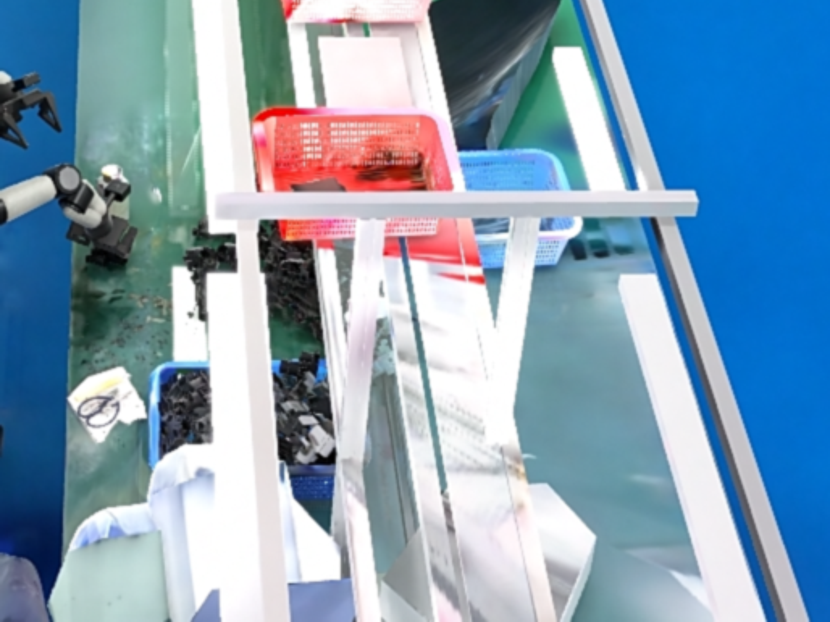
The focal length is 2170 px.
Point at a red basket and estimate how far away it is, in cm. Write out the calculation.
Pixel: (446, 168)
Opposite edges: (255, 150), (454, 150)
Apparent size = 454 - 255 = 199 px
Actual size ≈ 38.5 cm
Distance from the camera = focal length × actual size / apparent size = 2170 × 38.5 / 199 = 419.8 cm
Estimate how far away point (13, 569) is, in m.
4.207
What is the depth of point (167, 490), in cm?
363.0
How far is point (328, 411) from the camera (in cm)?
398.0
